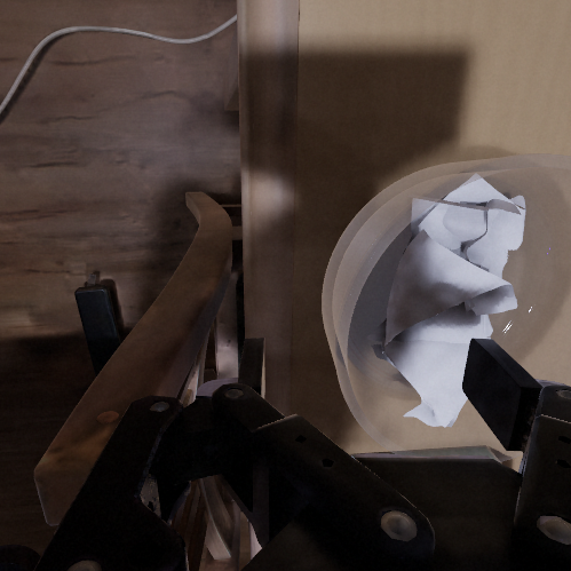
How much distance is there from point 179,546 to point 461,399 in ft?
0.669

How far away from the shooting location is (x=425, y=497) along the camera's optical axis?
84 mm

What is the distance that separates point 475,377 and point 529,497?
82mm

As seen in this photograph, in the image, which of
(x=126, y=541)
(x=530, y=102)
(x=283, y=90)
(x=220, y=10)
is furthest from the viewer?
(x=220, y=10)

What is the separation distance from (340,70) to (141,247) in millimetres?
853

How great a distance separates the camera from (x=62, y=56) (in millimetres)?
875

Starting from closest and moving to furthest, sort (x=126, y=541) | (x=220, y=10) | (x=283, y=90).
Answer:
(x=126, y=541) → (x=283, y=90) → (x=220, y=10)

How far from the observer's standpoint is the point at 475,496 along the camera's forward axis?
8.5cm

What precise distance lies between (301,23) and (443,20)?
0.220 ft

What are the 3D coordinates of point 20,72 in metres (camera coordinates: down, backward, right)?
(-0.389, -0.862, -0.492)

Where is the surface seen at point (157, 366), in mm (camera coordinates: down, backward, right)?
(46, -243, -71)

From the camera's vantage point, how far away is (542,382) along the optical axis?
136mm

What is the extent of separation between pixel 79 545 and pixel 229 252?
1.427 ft

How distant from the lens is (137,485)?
8.2 cm

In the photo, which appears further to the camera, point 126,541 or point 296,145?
point 296,145

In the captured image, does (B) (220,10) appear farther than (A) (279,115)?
Yes

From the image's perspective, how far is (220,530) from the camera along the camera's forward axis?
0.590 m

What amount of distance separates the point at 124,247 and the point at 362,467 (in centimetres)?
99.5

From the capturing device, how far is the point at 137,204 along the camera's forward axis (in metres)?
0.975

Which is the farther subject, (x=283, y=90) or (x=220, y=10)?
(x=220, y=10)

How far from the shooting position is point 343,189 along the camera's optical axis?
24.3 centimetres

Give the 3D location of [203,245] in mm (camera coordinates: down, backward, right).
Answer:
(-43, -515, -94)

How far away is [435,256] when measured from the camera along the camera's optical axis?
214 mm
